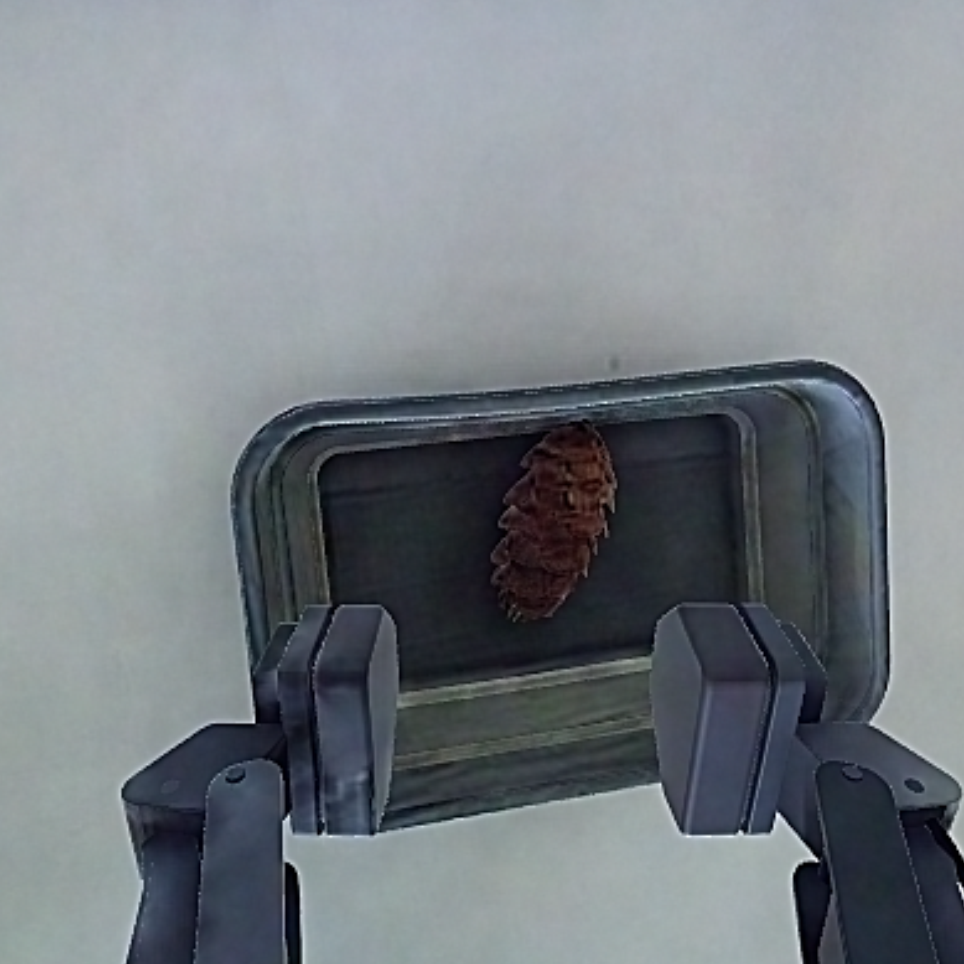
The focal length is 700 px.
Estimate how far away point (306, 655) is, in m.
0.109
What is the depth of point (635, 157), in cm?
23.7
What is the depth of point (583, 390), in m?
0.174
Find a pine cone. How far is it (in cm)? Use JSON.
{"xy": [561, 491], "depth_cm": 20.5}
